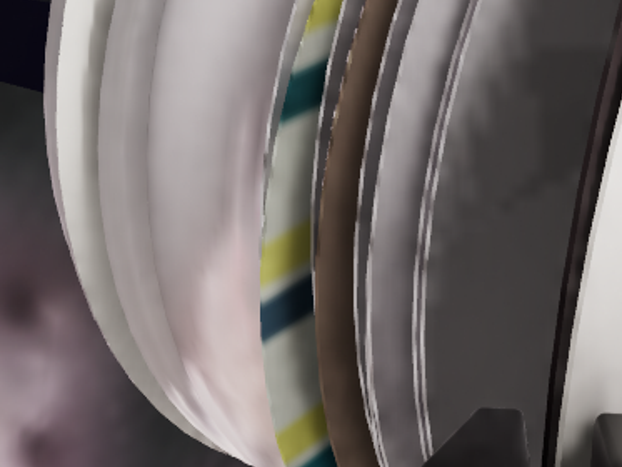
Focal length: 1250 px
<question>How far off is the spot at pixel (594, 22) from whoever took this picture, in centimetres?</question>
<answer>14 centimetres</answer>
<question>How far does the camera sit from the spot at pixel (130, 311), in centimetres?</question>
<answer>18 centimetres</answer>
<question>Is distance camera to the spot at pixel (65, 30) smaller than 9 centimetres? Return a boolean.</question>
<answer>false</answer>
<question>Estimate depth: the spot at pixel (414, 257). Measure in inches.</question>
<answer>5 inches</answer>
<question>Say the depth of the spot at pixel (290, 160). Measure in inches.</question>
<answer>6 inches</answer>
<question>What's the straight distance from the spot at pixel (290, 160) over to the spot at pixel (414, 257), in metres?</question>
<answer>0.02 metres</answer>
